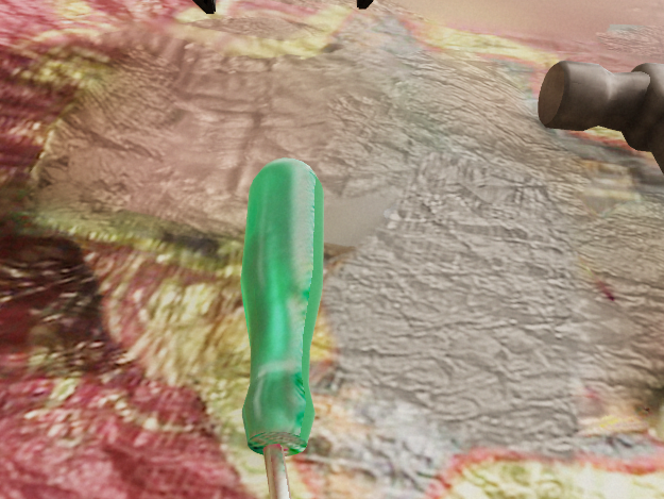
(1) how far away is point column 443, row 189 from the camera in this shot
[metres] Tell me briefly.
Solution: 0.235m.
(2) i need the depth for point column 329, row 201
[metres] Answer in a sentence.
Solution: Point column 329, row 201 sits about 0.223m away.
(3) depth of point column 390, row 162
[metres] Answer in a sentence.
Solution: The camera is 0.244m from point column 390, row 162.
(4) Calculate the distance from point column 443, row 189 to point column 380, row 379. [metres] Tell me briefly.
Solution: Looks like 0.096m.
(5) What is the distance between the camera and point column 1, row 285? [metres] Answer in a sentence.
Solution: The depth is 0.178m.
